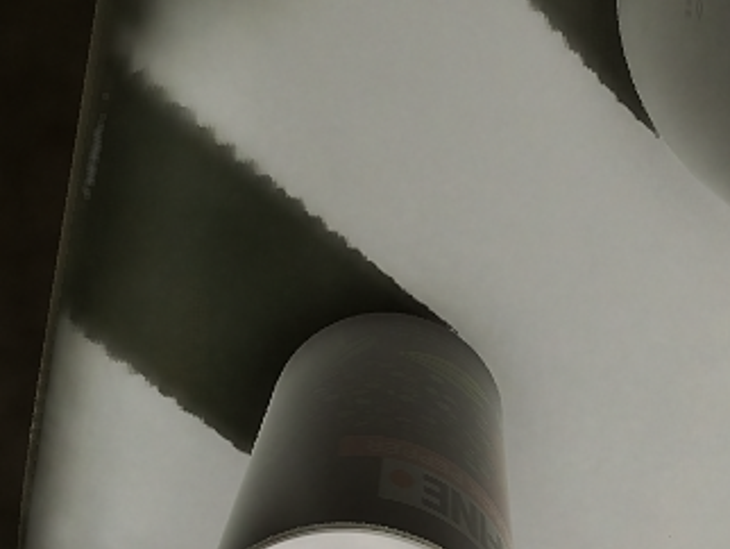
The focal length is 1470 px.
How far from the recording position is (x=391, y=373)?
0.218 metres

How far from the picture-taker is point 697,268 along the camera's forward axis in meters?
0.249

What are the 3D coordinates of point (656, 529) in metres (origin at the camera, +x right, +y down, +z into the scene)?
(0.052, 0.045, 0.261)

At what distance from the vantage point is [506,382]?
0.833 feet

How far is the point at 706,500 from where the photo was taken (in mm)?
260

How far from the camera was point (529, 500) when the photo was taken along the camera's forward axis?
25.9cm

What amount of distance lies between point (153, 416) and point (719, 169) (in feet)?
0.367

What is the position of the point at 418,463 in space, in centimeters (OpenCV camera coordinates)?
(0.7, 2.4, 18.7)

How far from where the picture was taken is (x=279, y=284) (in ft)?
0.821

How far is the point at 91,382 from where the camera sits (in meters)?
0.255

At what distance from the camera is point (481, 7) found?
239 mm

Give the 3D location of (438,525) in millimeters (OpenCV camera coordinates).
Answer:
(9, 29, 171)

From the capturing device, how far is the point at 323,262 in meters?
0.249
